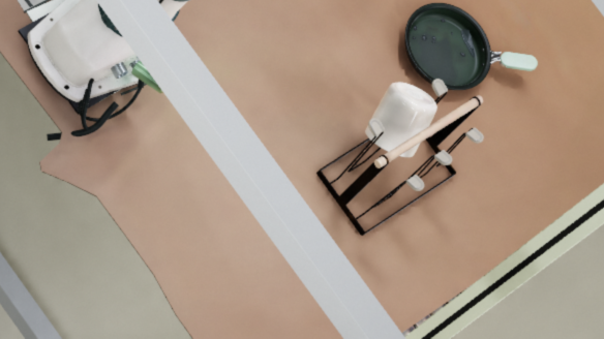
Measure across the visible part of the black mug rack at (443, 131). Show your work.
Physical span ≈ 28.9 cm
Edge pixels: (335, 199), (482, 100)
Apparent span = sqrt((482 - 335)^2 + (199 - 100)^2) = 177 px
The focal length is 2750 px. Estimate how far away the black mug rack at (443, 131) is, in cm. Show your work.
Depth = focal length * physical span / apparent span = 2750 * 28.9 / 177 = 449.0 cm
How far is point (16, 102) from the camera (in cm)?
518.5
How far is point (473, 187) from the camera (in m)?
4.62
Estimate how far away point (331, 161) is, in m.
4.53
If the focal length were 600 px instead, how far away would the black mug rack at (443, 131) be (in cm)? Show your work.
Depth = focal length * physical span / apparent span = 600 * 28.9 / 177 = 98.0 cm
